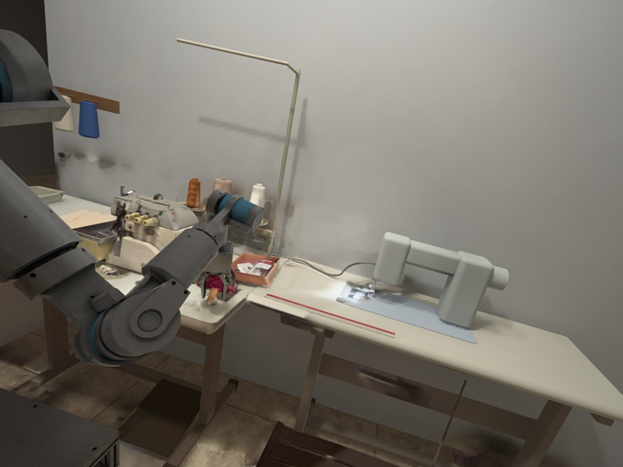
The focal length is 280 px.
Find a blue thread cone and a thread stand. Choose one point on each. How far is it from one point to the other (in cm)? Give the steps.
Blue thread cone: pixel (86, 125), depth ~ 117.8 cm
Thread stand: pixel (291, 114), depth ~ 102.7 cm
Difference in the image plane ~ 90.6 cm
Depth difference = 117.8 - 102.7 = 15.1 cm
Distance = sqrt(difference in the image plane**2 + depth difference**2) = sqrt(90.6**2 + 15.1**2) = 91.8 cm
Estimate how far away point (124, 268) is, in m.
0.888
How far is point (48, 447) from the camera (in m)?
0.761
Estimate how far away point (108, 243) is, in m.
0.870
